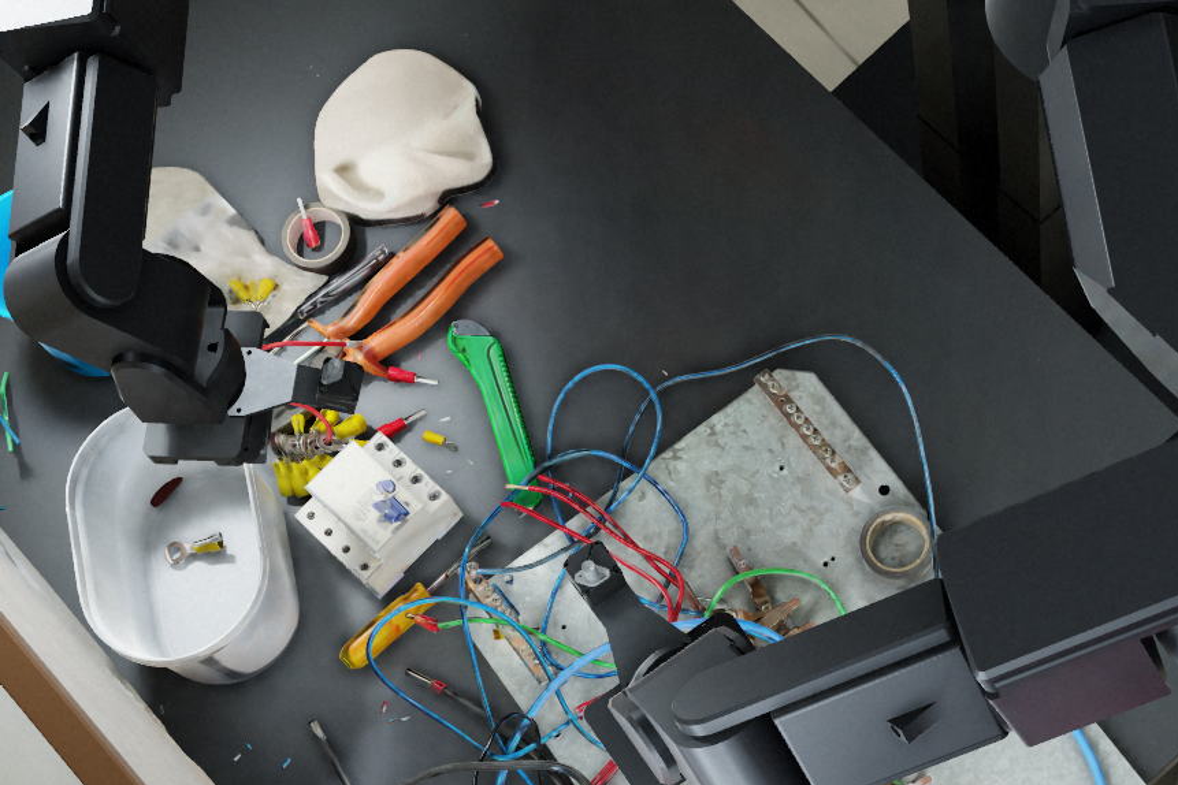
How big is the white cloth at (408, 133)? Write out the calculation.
Actual size ~ 12.9 cm
Edge pixels: (314, 157), (481, 116)
Size in pixels = sqrt((481 - 314)**2 + (157 - 116)**2) = 172 px
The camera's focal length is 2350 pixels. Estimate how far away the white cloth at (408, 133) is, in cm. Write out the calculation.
Depth = focal length * actual size / size in pixels = 2350 * 12.9 / 172 = 176.2 cm
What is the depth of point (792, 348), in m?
1.687
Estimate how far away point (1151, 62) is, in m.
1.189
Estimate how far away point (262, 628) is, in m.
1.628
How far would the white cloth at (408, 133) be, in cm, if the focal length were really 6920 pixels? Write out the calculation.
Depth = focal length * actual size / size in pixels = 6920 * 12.9 / 172 = 519.0 cm
